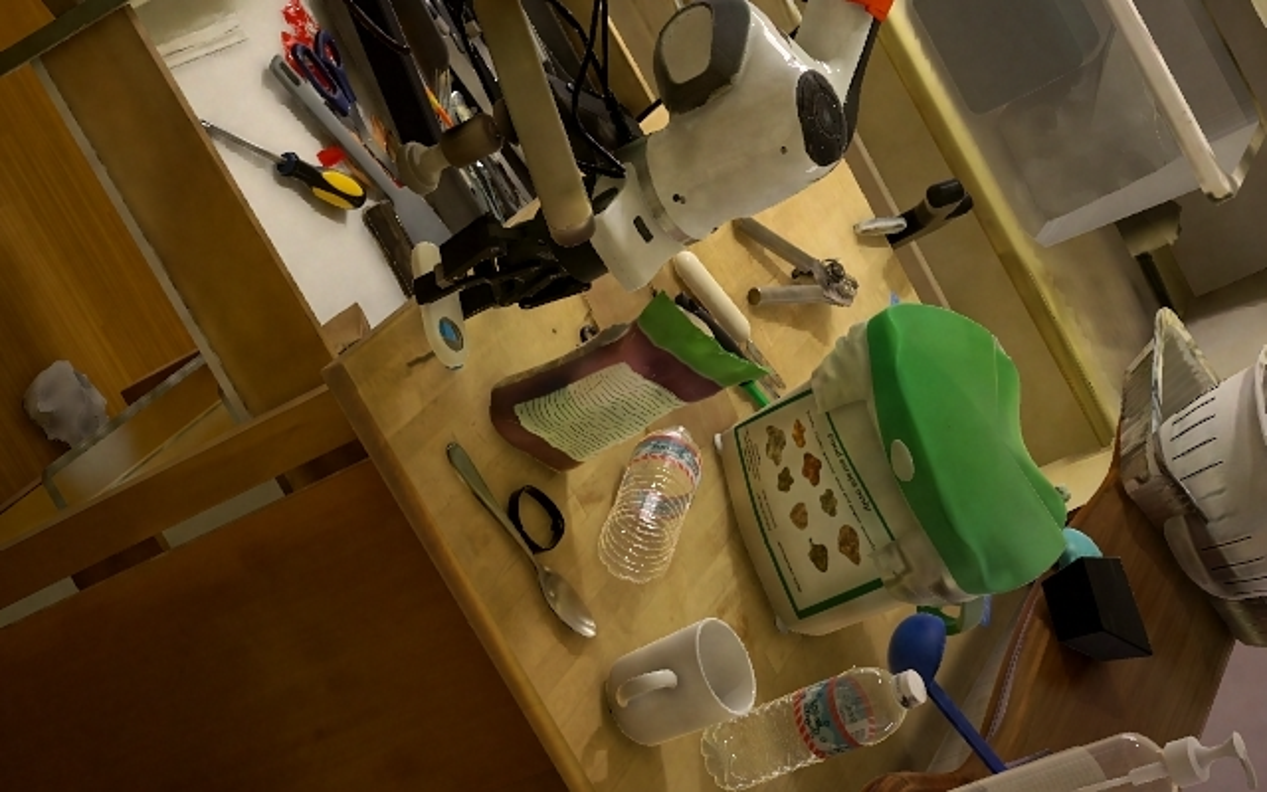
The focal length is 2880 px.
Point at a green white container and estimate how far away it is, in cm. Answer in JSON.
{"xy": [917, 398], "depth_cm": 247.7}
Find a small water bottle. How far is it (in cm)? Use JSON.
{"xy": [808, 739], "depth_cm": 232.3}
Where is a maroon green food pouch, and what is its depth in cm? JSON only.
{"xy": [545, 406], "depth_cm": 228.8}
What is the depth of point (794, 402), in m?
2.56
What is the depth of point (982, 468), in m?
2.50
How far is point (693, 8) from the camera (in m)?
2.12
